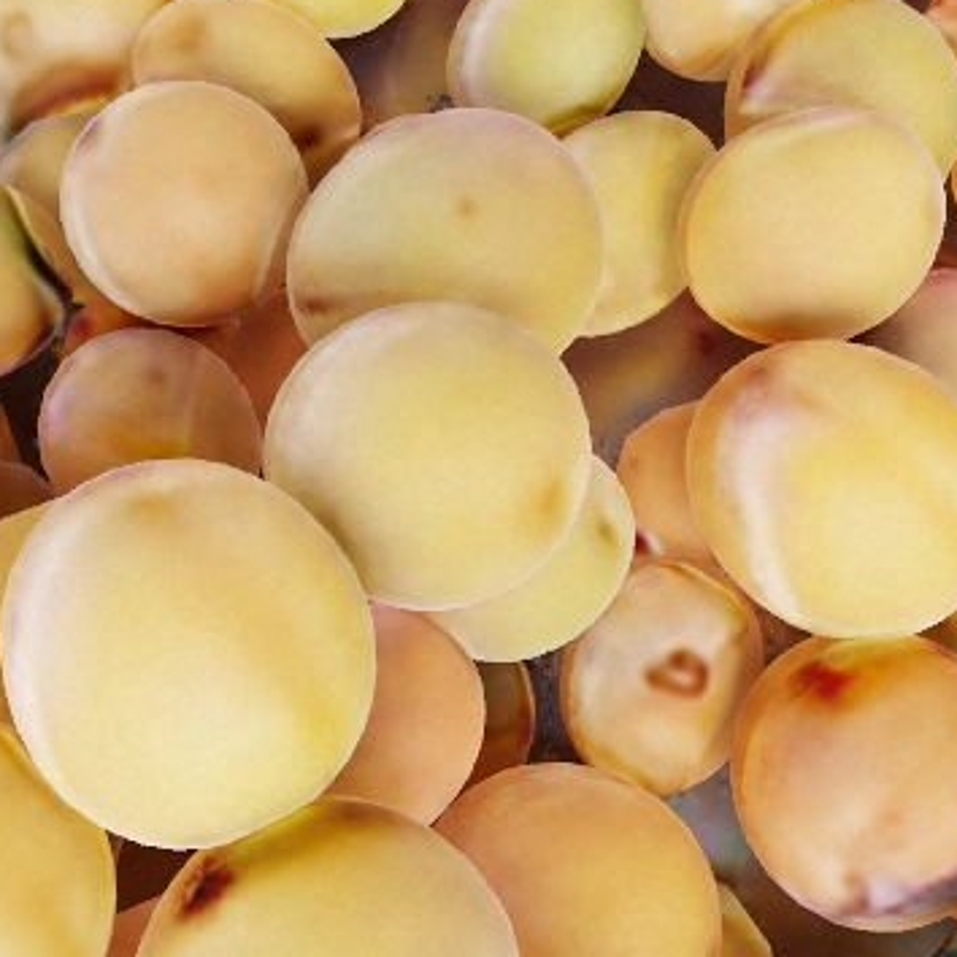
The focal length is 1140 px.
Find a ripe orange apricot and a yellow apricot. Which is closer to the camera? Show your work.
Ripe orange apricot: pixel (890, 796), depth ~ 15.3 cm
Yellow apricot: pixel (212, 204), depth ~ 18.4 cm
Comparison: 15.3 < 18.4
Answer: ripe orange apricot
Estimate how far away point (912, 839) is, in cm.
15.2
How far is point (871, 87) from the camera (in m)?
0.20
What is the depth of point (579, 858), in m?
0.16
